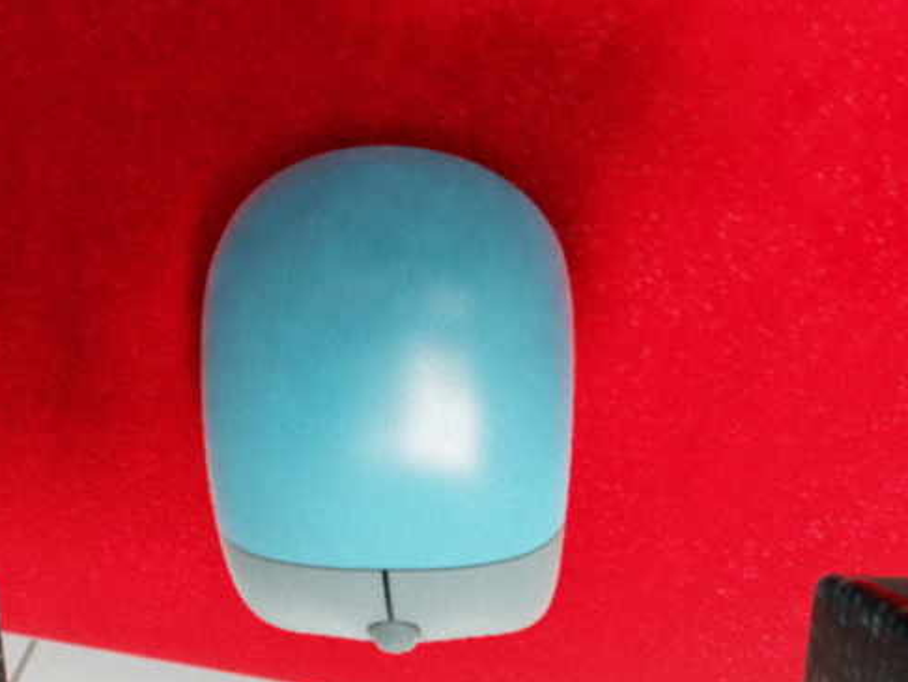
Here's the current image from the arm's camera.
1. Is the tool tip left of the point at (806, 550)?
Yes
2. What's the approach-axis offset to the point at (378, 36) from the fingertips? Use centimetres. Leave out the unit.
4.9
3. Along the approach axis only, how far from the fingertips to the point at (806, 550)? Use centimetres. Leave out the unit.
8.4
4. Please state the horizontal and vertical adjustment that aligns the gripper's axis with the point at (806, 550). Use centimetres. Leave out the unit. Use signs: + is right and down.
[7.9, 3.1]
